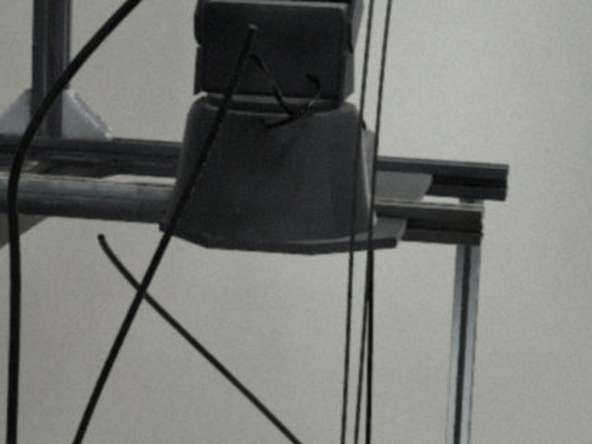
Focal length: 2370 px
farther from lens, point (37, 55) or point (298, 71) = point (37, 55)
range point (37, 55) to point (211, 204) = 0.3 m
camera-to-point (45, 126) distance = 1.5 m
